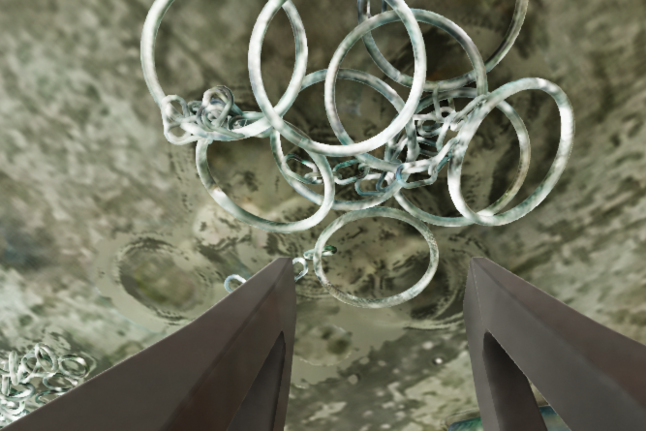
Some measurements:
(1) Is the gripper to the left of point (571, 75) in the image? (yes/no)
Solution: Yes
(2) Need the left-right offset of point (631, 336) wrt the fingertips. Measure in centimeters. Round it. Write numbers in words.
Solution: Six centimetres to the right
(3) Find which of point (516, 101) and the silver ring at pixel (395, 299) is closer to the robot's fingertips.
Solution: The silver ring at pixel (395, 299)
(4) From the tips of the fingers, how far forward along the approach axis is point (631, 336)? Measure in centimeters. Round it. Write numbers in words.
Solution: One centimetre
